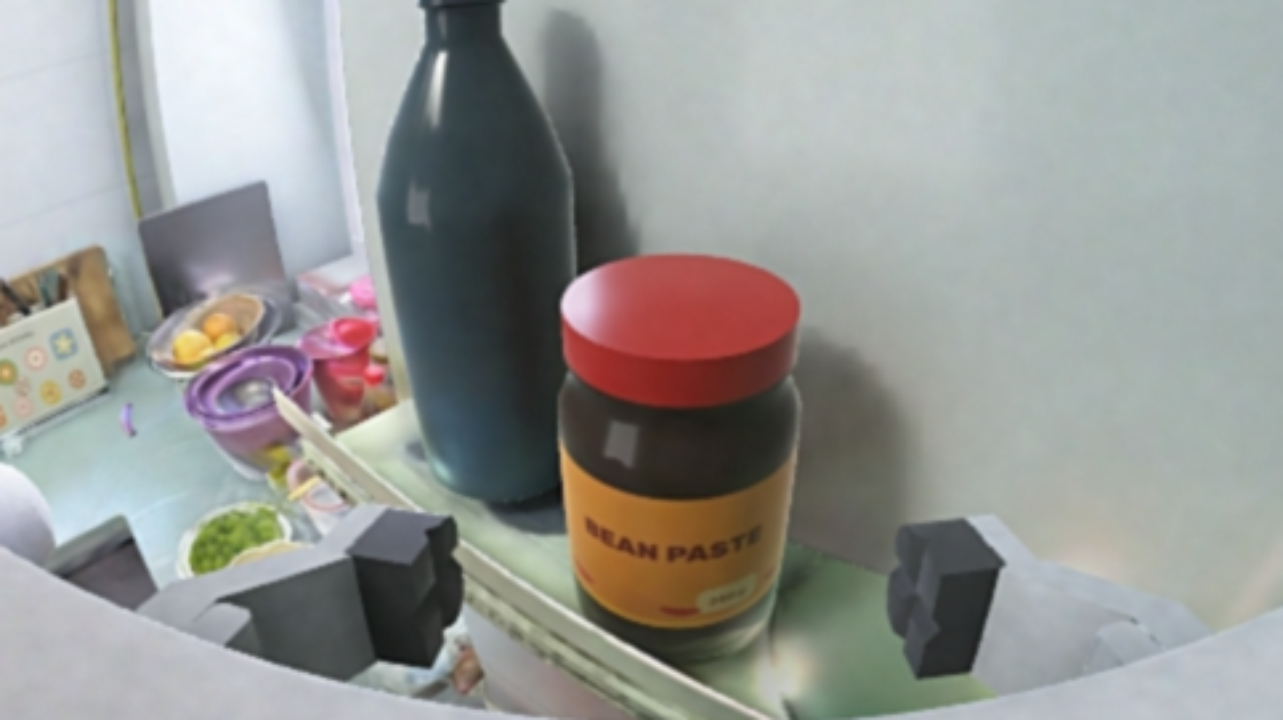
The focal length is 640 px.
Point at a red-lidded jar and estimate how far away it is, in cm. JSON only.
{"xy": [673, 437], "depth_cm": 13.6}
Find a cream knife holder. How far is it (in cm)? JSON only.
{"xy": [41, 378], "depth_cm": 85.6}
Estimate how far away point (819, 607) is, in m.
0.19
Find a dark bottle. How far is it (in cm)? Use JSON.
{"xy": [450, 139], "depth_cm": 18.3}
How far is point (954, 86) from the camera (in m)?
0.15
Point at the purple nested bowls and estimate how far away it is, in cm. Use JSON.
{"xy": [245, 434], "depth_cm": 78.6}
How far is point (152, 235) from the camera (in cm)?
98.9
